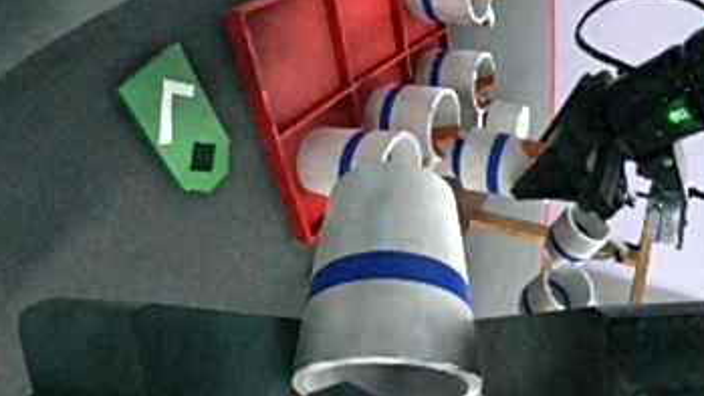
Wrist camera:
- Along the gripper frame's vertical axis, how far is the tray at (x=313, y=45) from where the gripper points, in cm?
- up by 13.2 cm
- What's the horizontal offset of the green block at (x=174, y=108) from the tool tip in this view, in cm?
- left by 10.6 cm
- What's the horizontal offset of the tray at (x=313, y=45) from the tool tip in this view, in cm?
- left by 5.4 cm
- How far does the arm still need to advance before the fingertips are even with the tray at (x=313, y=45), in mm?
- approx. 149 mm
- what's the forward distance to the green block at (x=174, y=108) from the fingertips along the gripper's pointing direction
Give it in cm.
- approx. 6.6 cm
